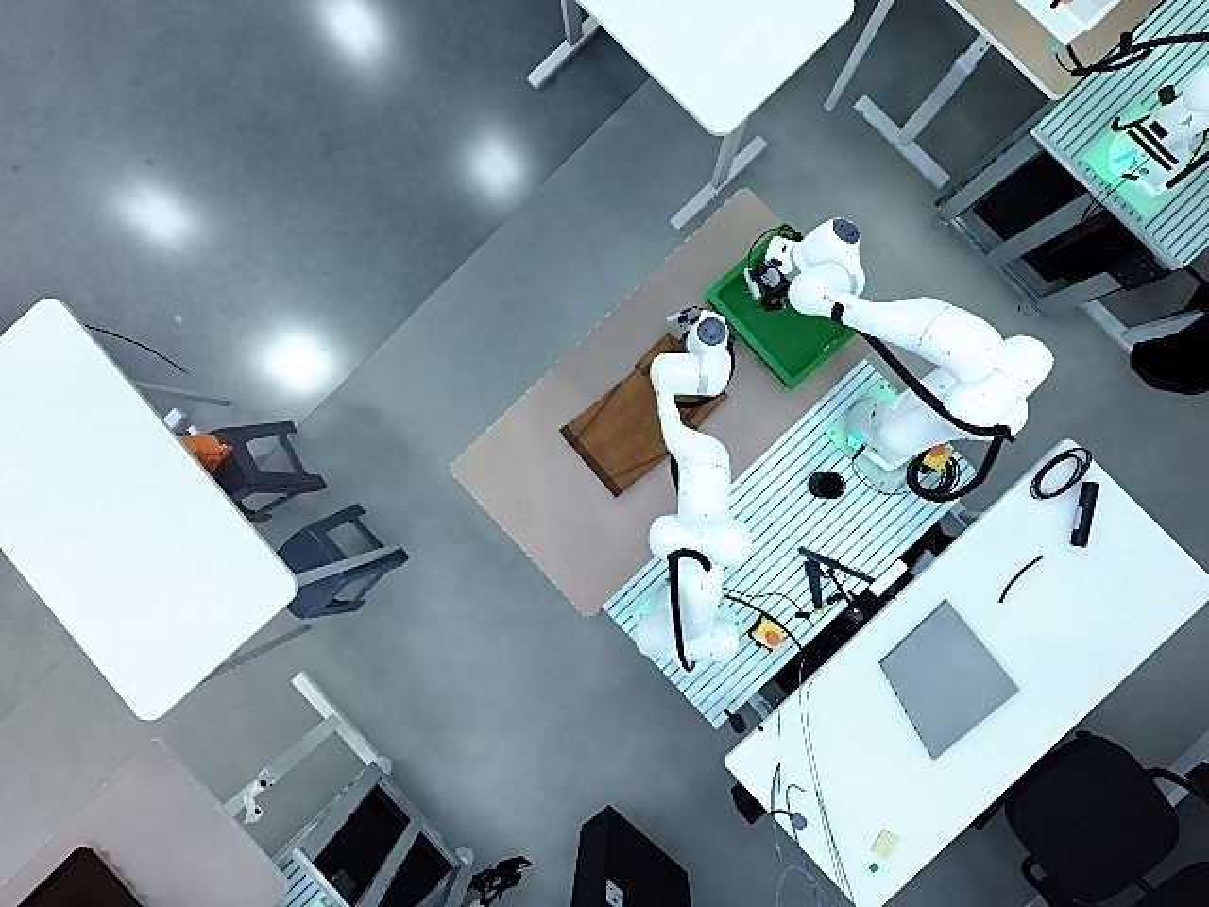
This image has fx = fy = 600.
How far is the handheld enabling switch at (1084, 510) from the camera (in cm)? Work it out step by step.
Real span ~ 18.5 cm
Endpoints: (1077, 545), (1090, 482)
Apparent span = sqrt((1090 - 1077)**2 + (545 - 482)**2) = 64 px
Distance from the camera = focal length * real span / apparent span = 600 * 18.5 / 64 = 173.4 cm
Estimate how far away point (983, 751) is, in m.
1.740
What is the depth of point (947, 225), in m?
2.502
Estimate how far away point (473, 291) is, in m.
2.678
